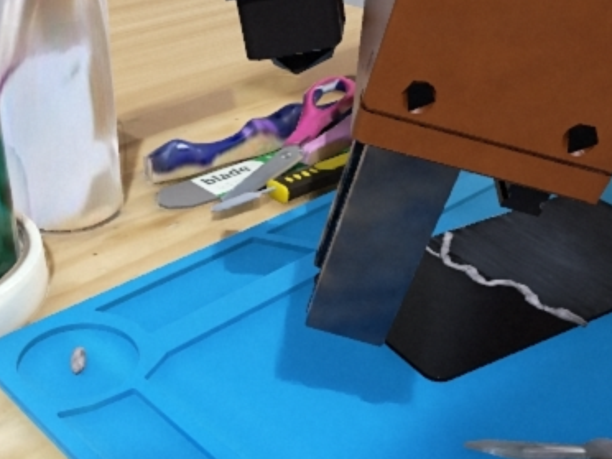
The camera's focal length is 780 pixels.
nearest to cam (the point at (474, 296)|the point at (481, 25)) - The point at (481, 25)
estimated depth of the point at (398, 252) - 21 centimeters
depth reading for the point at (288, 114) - 45 centimeters
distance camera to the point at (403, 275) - 22 centimeters
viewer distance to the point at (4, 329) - 28 centimeters
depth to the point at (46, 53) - 32 centimeters
